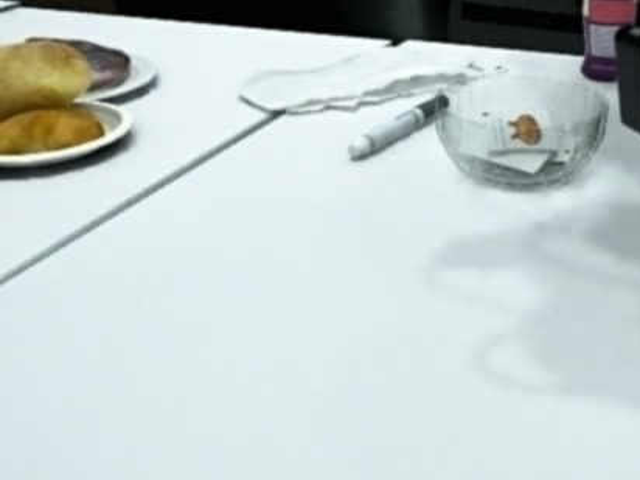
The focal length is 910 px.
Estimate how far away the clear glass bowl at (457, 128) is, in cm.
62.5
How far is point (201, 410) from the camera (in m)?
0.412
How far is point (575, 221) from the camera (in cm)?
59.3
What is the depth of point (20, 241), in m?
0.574
